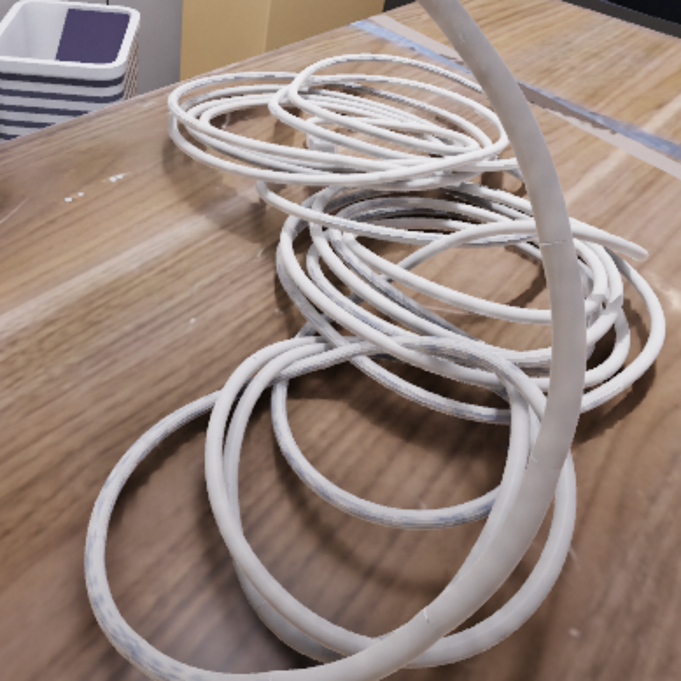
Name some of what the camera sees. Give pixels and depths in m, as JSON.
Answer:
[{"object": "white cable", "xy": [527, 505], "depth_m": 0.122}]

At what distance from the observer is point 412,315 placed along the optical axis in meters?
0.25

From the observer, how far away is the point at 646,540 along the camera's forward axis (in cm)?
23.9

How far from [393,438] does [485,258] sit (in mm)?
116

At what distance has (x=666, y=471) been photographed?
10.23 inches

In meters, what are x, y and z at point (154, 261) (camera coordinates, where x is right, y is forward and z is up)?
(-0.076, 0.286, 0.033)

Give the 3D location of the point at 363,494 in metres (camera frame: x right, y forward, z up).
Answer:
(0.006, 0.230, -0.045)

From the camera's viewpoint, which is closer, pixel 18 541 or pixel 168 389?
pixel 18 541

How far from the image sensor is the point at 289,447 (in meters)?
0.22

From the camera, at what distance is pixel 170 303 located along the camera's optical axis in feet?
0.89

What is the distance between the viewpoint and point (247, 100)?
1.252 feet

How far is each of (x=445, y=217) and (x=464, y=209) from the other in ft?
0.05

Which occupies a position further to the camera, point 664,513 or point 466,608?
point 664,513

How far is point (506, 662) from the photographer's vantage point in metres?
0.20

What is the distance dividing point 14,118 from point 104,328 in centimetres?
95.2

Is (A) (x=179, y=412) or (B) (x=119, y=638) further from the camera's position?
(A) (x=179, y=412)

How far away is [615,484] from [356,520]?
0.09 metres

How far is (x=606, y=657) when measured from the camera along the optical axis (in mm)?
211
